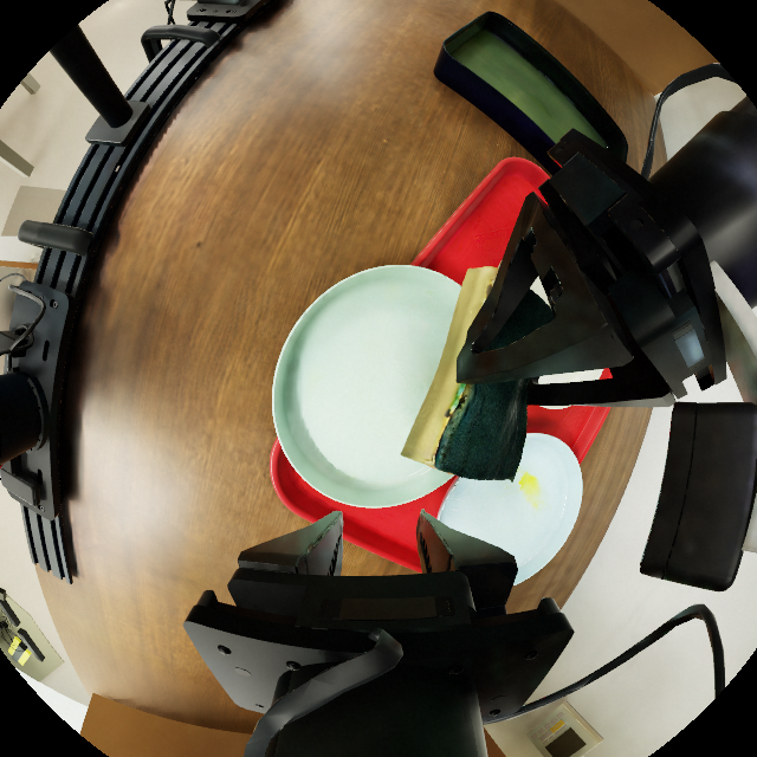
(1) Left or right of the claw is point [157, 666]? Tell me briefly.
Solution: Easy: left.
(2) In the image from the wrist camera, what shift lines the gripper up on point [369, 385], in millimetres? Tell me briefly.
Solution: 8 millimetres to the left and 55 millimetres up.
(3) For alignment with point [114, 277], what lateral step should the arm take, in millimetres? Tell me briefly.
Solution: Roughly 210 millimetres to the left for point [114, 277].
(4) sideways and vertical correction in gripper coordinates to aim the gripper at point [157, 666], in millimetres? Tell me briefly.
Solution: It's 290 millimetres to the left and 309 millimetres down.
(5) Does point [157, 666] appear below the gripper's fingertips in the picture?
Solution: Yes.
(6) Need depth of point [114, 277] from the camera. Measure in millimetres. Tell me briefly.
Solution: That's 184 millimetres.
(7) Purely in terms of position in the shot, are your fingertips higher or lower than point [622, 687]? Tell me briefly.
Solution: In the shot, the fingertips appear higher than point [622, 687].
